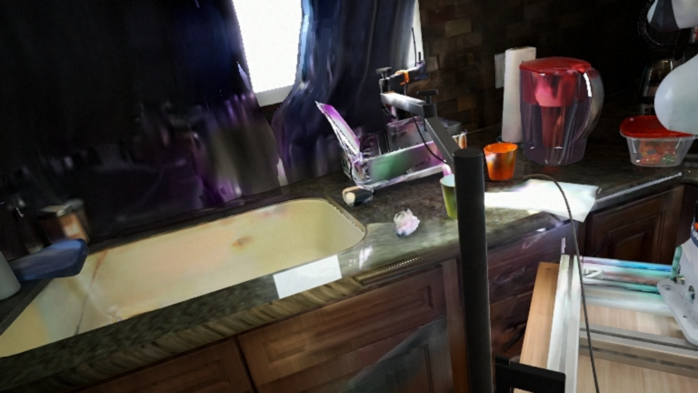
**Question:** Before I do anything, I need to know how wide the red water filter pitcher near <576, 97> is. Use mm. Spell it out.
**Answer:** Two hundred four millimetres

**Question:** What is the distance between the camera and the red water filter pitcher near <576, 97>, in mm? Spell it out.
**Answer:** One thousand nineteen millimetres

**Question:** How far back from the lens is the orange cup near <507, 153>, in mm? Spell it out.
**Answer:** One thousand fifty-three millimetres

